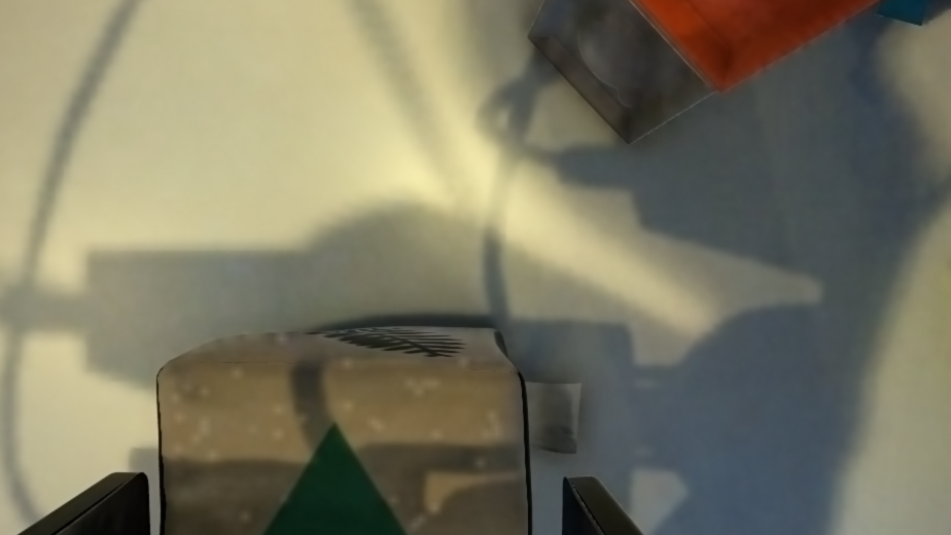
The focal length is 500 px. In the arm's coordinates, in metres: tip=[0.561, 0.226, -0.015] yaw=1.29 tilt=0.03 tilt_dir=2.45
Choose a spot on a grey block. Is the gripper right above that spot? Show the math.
Grey block: at (596, 24)
Going straight down, the gripper lands at: (382, 411)
Error right in the image ≈ 0.065 m
Error up in the image ≈ 0.123 m
Image right, in the arm's axes = (cos(yaw), sin(yaw)) = (cos(1.29), sin(1.29)) = (0.277, 0.961)
Image up, in the arm's axes = (-sin(yaw), cos(yaw)) = (-0.961, 0.277)
Move = error right × image right + error up × image up = 0.065 × (0.277, 0.961) + 0.123 × (-0.961, 0.277) = (-0.100, 0.097) m
New position = tip + move = (0.561, 0.226) + (-0.100, 0.097) = (0.461, 0.323) m
Distance to move = √((-0.100)² + 0.097²) = 0.139 m
Lined up (within 0.02 m)? 0.139 ≥ 0.02, so no
